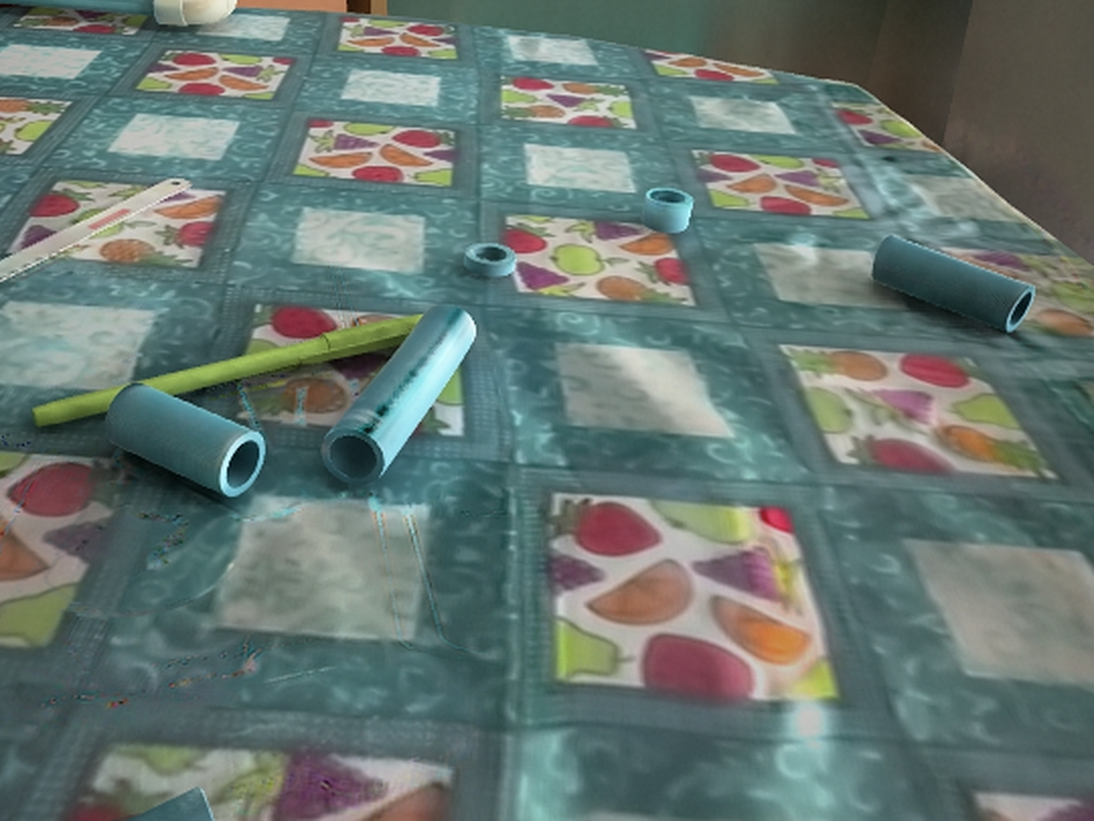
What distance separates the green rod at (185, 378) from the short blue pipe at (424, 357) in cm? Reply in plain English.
A string stretched from the green rod at (185, 378) to the short blue pipe at (424, 357) would measure 8.1 centimeters.
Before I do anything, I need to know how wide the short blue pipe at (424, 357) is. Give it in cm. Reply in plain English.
Measured across, the short blue pipe at (424, 357) comes to 2.1 centimeters.
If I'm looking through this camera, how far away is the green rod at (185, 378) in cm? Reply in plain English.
The range from the camera to the green rod at (185, 378) is 42.0 centimeters.
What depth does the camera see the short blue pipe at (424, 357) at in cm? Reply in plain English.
The distance from the camera to the short blue pipe at (424, 357) is 41.6 centimeters.
